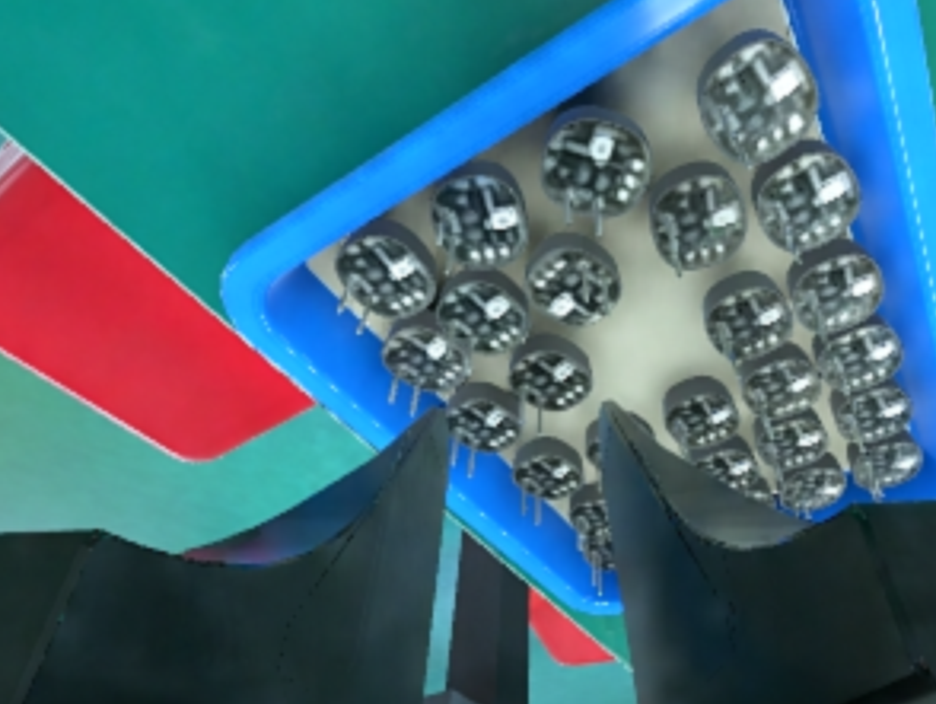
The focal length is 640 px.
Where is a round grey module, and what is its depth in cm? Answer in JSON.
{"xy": [539, 383], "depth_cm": 20.8}
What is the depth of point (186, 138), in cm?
16.6
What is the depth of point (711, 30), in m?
0.15
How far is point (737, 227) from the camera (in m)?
0.17
